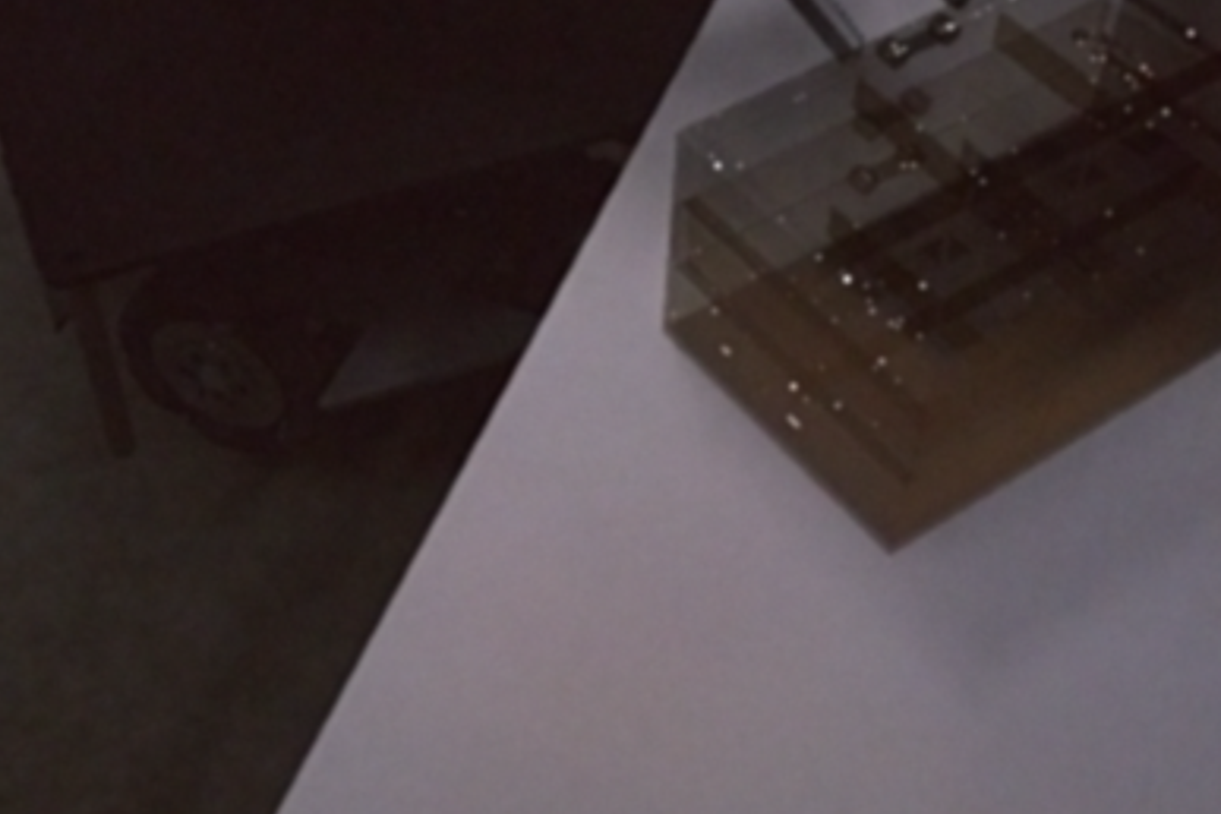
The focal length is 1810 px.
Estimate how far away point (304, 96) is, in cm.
120.4
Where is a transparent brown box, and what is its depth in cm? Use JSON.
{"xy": [957, 288], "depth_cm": 58.2}
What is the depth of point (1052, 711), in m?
0.596
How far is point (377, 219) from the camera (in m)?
1.370
